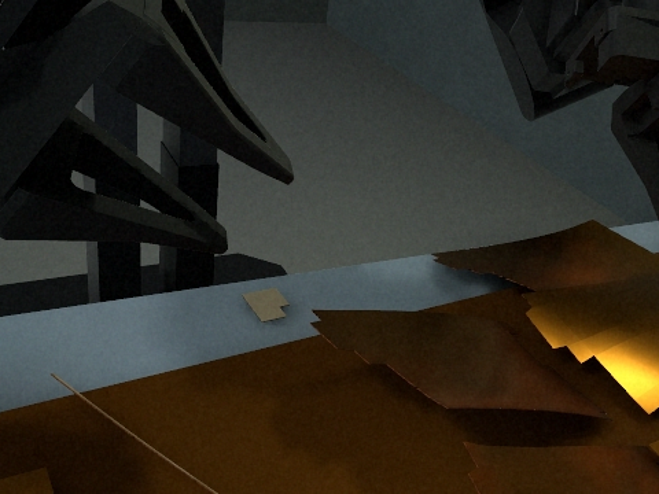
If I'm looking through this camera, how far away is point (x=176, y=13)? I need it in millimeters. Answer: Point (x=176, y=13) is at a depth of 236 mm.
What is the distance between the camera and point (x=319, y=196)? I need it in millimeters. Answer: Measured from the camera, point (x=319, y=196) is 2190 mm away.
What's the 3D distance point (x=275, y=408) to the small beige scrap at (x=268, y=302)? I need it in millimeters. Answer: distance from point (x=275, y=408) to the small beige scrap at (x=268, y=302) is roughly 86 mm
Along the viewing direction, how far away is the small beige scrap at (x=268, y=302)? I need it in millimeters. Answer: The small beige scrap at (x=268, y=302) appears at a camera distance of 393 mm.
Could you estimate how far point (x=14, y=87) is from the camera? I need it in millimeters. Answer: Looking through the camera, point (x=14, y=87) is about 199 mm away.
Give me the depth of point (x=275, y=408). I need it in millimeters. Answer: The estimated depth of point (x=275, y=408) from the camera is 316 mm.
Is the camera more than 400 mm away from point (x=144, y=181)? Answer: No.
